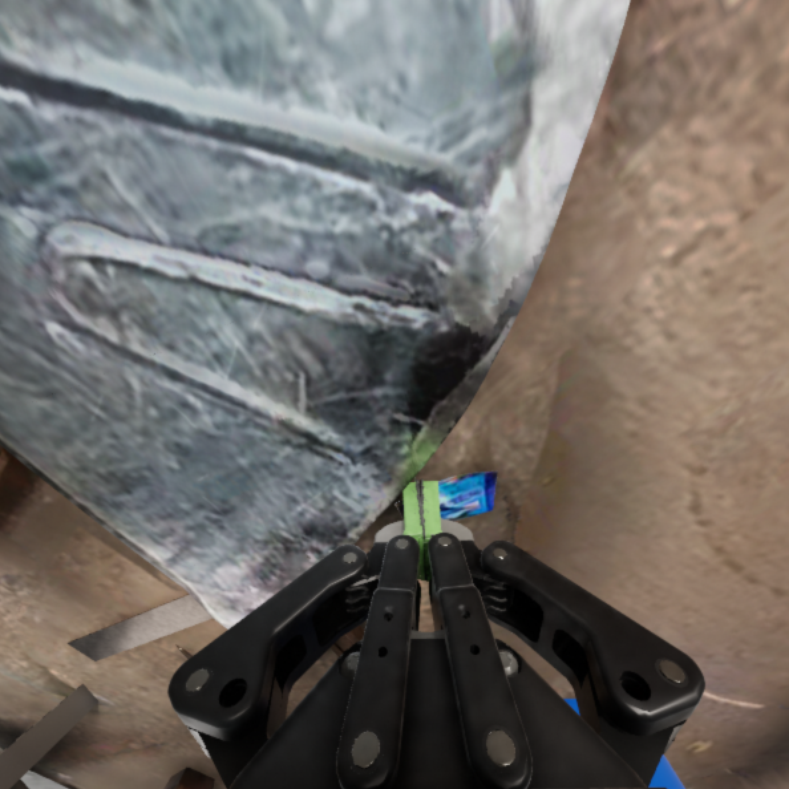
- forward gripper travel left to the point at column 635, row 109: 15 millimeters.
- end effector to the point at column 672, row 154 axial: 15 millimeters.
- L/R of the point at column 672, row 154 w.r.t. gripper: Right.
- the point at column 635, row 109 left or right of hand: Right.
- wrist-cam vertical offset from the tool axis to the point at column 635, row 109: Up 147 millimeters.
